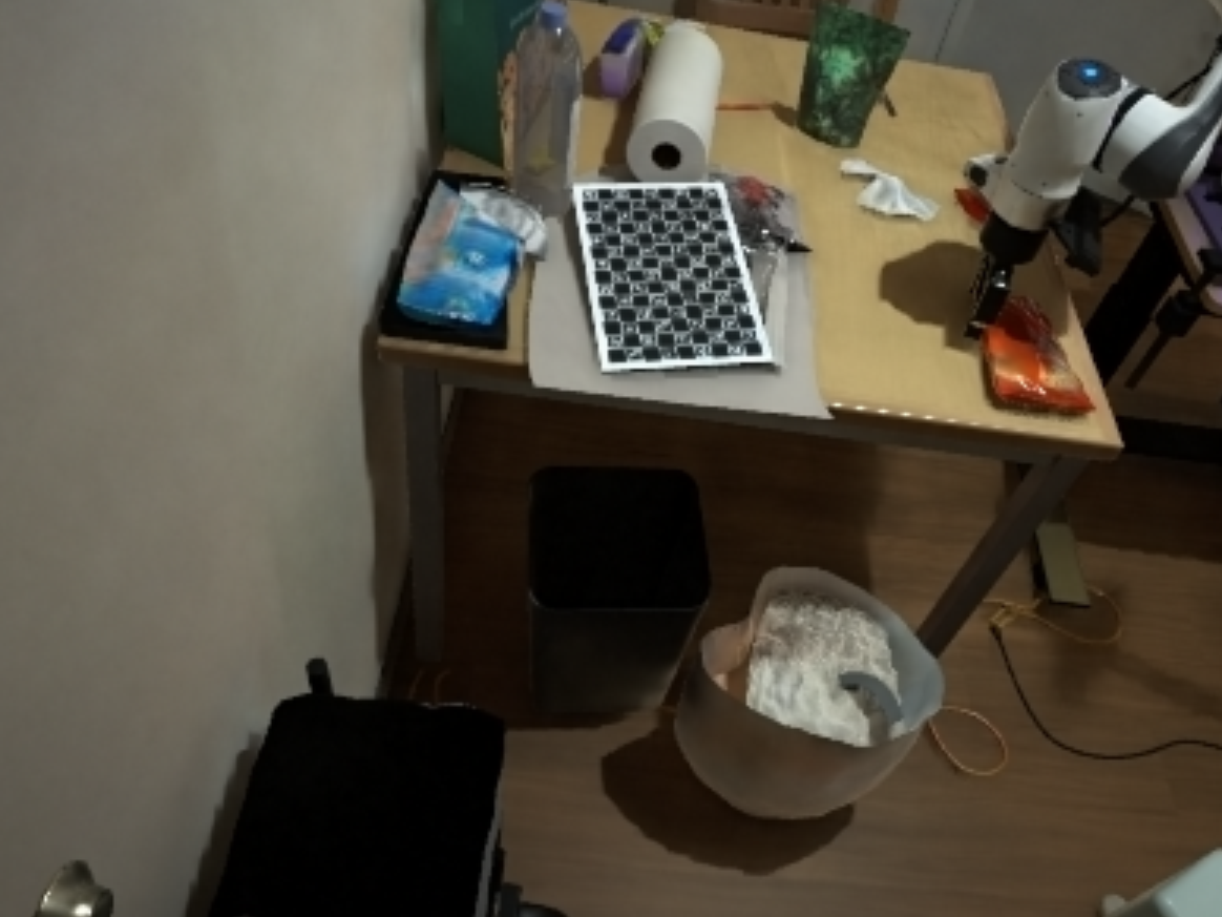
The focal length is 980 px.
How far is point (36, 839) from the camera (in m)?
0.529
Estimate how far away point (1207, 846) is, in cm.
165.4
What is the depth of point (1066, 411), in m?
1.204
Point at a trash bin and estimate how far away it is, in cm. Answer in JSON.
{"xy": [817, 713], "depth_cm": 132.6}
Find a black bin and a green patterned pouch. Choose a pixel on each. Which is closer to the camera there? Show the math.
Black bin: at (644, 527), depth ≈ 162.8 cm
Green patterned pouch: at (848, 61), depth ≈ 143.9 cm
Compare the depths: 143.9 < 162.8
Answer: green patterned pouch
